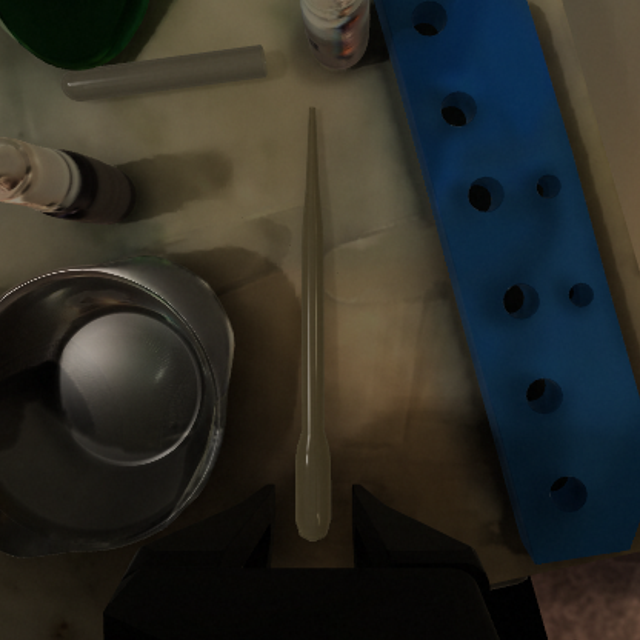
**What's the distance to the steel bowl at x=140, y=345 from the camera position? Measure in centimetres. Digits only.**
18.7

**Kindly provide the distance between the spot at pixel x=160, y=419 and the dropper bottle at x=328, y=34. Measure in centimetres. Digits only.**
14.8

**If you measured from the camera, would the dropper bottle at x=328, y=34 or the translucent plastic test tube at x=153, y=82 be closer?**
dropper bottle

